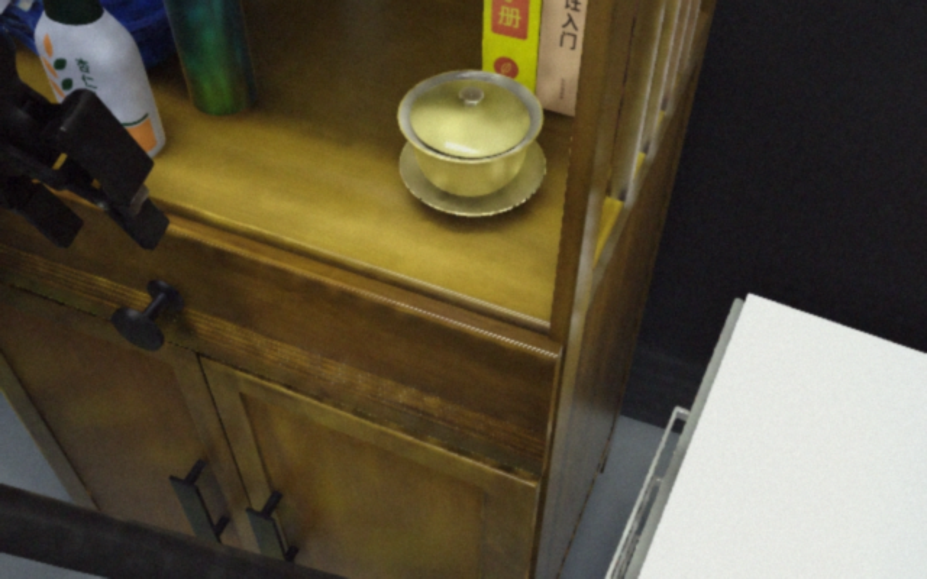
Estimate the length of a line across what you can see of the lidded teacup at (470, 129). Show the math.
Physical size ≈ 9.5 cm
Edges: (415, 157), (537, 97)
Apparent size = √((537 − 415)² + (157 − 97)²) = 136 px
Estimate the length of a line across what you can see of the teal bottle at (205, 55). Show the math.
Physical size ≈ 5.4 cm
Edges: (179, 60), (250, 47)
Apparent size = √((250 − 179)² + (60 − 47)²) = 72 px
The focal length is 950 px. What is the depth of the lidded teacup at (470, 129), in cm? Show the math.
Distance = focal length × physical size / apparent size = 950 × 9.5 / 136 = 66.4 cm
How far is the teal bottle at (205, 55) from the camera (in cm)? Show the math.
Distance = focal length × physical size / apparent size = 950 × 5.4 / 72 = 71.2 cm
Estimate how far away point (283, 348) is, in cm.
74.2
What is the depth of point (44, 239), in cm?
76.9
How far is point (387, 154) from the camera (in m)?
0.724
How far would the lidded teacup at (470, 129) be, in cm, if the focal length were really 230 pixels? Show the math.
Distance = focal length × physical size / apparent size = 230 × 9.5 / 136 = 16.1 cm
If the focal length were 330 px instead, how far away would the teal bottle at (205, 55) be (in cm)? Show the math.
Distance = focal length × physical size / apparent size = 330 × 5.4 / 72 = 24.8 cm
